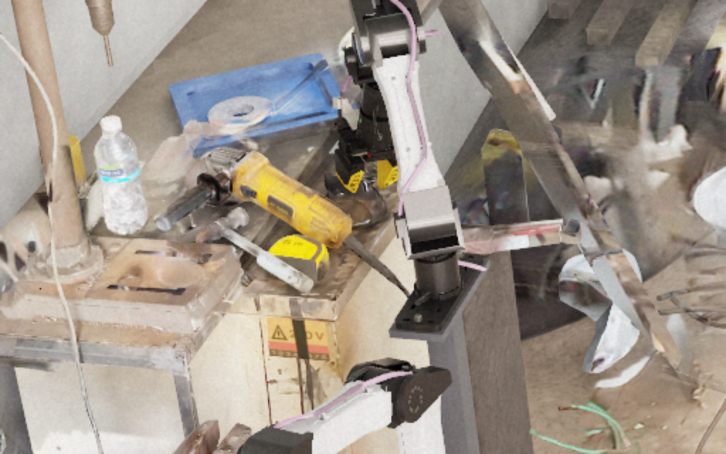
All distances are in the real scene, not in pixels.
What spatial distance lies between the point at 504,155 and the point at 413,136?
5.805 feet

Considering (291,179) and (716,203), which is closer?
(291,179)

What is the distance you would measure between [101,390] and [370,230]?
0.48 metres

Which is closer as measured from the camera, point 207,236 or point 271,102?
point 207,236

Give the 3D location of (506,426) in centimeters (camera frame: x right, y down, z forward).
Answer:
(25.8, 35.8, 528.8)

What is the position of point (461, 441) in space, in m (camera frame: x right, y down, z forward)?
(0.142, 0.310, 4.255)

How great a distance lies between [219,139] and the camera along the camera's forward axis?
466.2cm

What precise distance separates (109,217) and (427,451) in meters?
0.78

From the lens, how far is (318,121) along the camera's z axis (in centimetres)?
467.5

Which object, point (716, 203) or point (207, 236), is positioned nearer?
point (207, 236)

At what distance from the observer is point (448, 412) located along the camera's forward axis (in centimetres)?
423.6

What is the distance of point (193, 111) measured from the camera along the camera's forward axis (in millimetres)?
4792

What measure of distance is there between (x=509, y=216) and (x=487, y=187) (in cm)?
7.6

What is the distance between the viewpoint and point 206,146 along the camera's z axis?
15.243 feet

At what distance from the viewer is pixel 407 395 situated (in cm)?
379.7

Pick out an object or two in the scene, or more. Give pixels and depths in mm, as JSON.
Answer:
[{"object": "angle grinder", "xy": [309, 213], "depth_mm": 4402}, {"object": "grey hammer", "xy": [233, 222], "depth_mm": 4423}, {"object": "clear water bottle", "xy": [119, 195], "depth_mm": 4432}]

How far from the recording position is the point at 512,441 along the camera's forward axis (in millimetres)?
5325

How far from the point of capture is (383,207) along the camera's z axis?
14.779 ft
